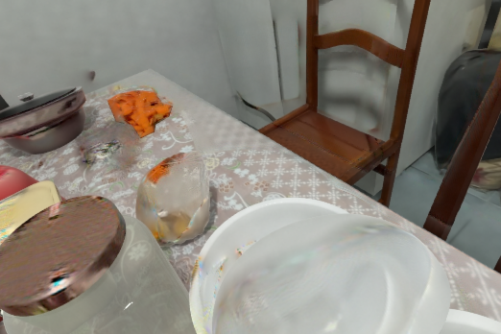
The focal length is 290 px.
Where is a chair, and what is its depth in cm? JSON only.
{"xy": [478, 141], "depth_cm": 43.8}
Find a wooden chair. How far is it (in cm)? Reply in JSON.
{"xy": [326, 136], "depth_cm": 112.4}
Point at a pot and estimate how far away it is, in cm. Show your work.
Pixel: (59, 127)
Endpoints: (27, 92), (36, 154)
Span in pixels = √((36 − 27)² + (154 − 92)²) = 63 px
Actual span ≈ 16.1 cm
Depth = focal length × actual span / span in pixels = 290 × 16.1 / 63 = 74.1 cm
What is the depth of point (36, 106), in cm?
69.0
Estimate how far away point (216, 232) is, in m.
0.371
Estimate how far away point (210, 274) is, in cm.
35.2
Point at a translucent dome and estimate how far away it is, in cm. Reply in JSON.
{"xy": [290, 308], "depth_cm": 20.5}
